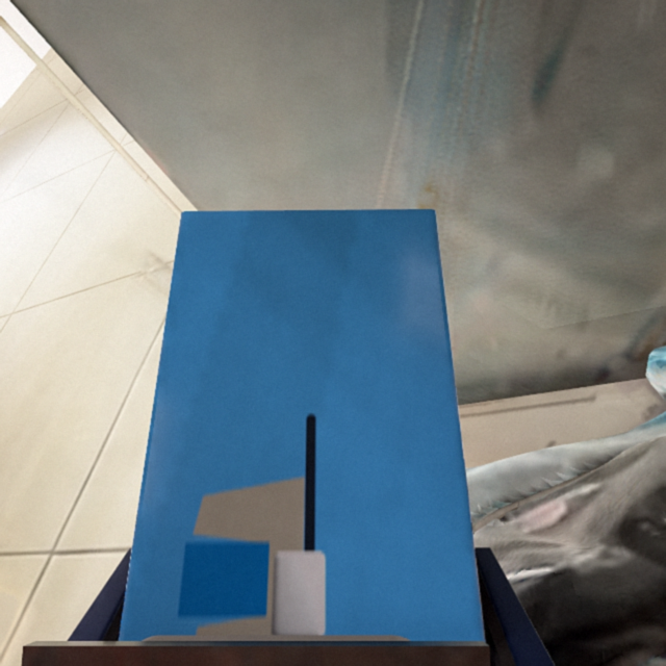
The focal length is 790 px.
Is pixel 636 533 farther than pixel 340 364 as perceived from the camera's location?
Yes

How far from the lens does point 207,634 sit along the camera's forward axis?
0.121 metres

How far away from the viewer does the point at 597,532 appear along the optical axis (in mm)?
292

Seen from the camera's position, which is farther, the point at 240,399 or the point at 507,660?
the point at 240,399

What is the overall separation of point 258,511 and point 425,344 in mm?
45

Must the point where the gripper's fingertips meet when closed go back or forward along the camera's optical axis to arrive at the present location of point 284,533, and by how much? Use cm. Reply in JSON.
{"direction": "back", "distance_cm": 2.4}

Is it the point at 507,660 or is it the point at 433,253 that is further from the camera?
the point at 433,253

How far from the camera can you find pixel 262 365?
0.150 meters

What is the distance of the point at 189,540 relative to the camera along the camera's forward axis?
130 millimetres

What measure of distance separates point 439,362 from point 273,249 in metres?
0.044

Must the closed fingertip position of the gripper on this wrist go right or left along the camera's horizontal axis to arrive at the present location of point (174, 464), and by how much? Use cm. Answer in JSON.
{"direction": "left", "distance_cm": 2.3}

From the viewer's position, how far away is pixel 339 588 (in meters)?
0.125

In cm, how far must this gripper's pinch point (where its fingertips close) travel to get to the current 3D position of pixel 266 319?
5.8

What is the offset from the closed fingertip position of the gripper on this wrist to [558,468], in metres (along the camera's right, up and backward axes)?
(0.101, -0.003, -0.184)

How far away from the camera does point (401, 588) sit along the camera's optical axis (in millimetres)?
125

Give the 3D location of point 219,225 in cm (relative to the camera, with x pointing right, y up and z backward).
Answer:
(-2.5, 2.3, -17.1)

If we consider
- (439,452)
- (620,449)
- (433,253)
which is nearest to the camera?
(439,452)

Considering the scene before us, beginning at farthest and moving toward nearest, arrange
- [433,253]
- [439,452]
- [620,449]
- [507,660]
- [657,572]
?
1. [620,449]
2. [657,572]
3. [433,253]
4. [439,452]
5. [507,660]

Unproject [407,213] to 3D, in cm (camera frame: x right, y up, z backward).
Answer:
(1.6, 2.6, -17.3)

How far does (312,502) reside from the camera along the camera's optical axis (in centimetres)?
13.3

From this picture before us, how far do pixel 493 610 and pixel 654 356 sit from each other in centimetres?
25.2

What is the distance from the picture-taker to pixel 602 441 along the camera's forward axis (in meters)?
0.341

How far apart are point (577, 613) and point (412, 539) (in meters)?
0.154

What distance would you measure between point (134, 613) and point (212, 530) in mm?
17

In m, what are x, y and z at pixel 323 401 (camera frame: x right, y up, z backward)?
(-0.002, -0.012, -0.145)

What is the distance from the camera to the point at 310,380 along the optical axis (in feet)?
0.484

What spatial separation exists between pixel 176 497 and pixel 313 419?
28 millimetres
